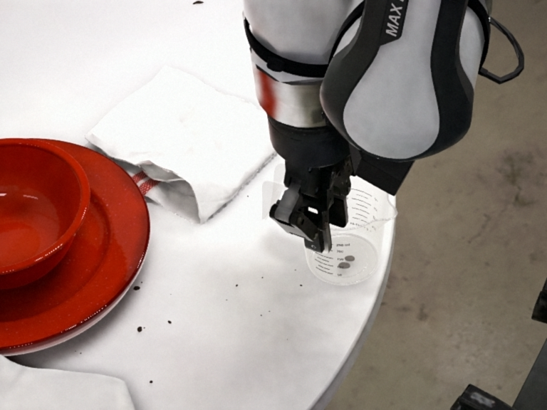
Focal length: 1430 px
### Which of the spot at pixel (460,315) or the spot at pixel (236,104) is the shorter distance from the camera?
The spot at pixel (236,104)

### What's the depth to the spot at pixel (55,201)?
4.4 feet

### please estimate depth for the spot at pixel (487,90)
8.3 feet

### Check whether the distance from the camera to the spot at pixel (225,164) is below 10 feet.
Yes

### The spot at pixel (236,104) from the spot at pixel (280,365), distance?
1.1 feet

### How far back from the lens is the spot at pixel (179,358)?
4.1 feet

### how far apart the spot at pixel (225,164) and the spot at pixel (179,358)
0.7 feet

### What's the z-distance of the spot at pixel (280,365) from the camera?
4.1 feet

